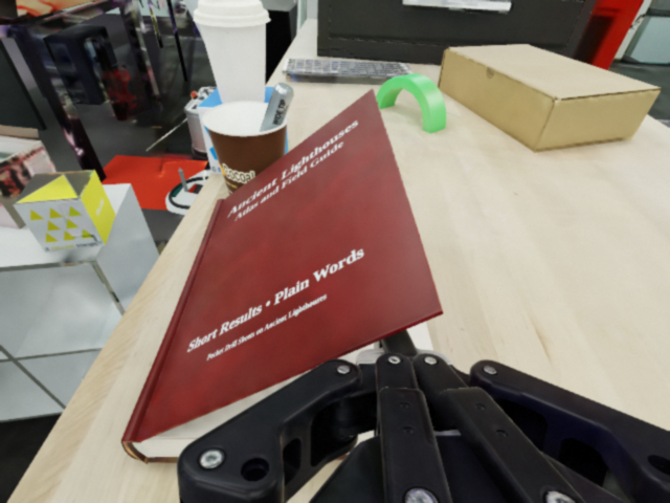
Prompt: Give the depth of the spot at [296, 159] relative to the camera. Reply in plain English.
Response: The spot at [296, 159] sits about 0.315 meters away.

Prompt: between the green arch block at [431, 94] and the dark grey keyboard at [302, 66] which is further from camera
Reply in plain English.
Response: The dark grey keyboard, I'd say.

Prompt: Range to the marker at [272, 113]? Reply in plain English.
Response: Roughly 0.359 meters.

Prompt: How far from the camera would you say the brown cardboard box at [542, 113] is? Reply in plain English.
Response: Around 0.551 meters.

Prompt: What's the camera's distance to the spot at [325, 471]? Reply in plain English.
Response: Maybe 0.226 meters.

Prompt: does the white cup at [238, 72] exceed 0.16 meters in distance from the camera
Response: yes

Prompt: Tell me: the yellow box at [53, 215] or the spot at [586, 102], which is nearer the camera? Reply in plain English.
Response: That would be the spot at [586, 102].

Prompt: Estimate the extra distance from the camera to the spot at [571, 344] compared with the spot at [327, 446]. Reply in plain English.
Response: The spot at [571, 344] is farther by 0.194 meters.

